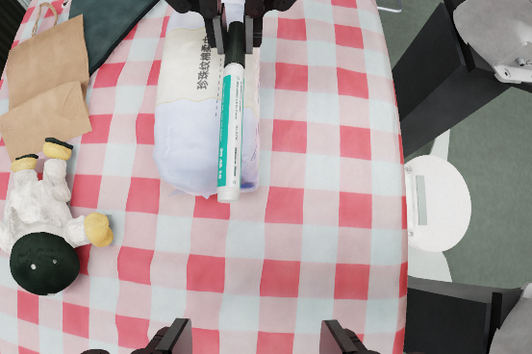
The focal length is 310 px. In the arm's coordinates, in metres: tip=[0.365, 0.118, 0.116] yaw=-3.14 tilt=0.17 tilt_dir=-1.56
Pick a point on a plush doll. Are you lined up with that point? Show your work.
Plush doll: pixel (38, 260)
Spot straight below the gripper: (254, 290)
Gap right in the image: about -0.222 m
Gap up in the image: about 0.024 m
Image right, in the arm's axes = (cos(yaw), sin(yaw)) = (cos(-3.14), sin(-3.14)) = (-1.000, -0.002)
Image up, in the arm's axes = (-sin(yaw), cos(yaw)) = (0.002, -1.000)
Move = gap right * image right + gap up * image up = -0.222 * (-1.000, -0.002) + 0.024 * (0.002, -1.000) = (0.222, -0.024) m
Goal = tip + move = (0.365, 0.118) + (0.222, -0.024) = (0.587, 0.094) m
Length of the move = sqrt(0.222^2 + (-0.024)^2) = 0.223 m
Lined up (within 0.02 m)? 0.223 >= 0.02, so no
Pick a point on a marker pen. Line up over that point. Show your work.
Marker pen: pixel (226, 165)
Spot straight below the gripper: (254, 290)
Gap right in the image: about -0.020 m
Gap up in the image: about 0.098 m
Image right, in the arm's axes = (cos(yaw), sin(yaw)) = (cos(-3.14), sin(-3.14)) = (-1.000, -0.002)
Image up, in the arm's axes = (-sin(yaw), cos(yaw)) = (0.002, -1.000)
Move = gap right * image right + gap up * image up = -0.020 * (-1.000, -0.002) + 0.098 * (0.002, -1.000) = (0.020, -0.098) m
Goal = tip + move = (0.365, 0.118) + (0.020, -0.098) = (0.385, 0.020) m
Length of the move = sqrt(0.020^2 + (-0.098)^2) = 0.100 m
Already lined up (within 0.02 m)? 0.100 >= 0.02, so no
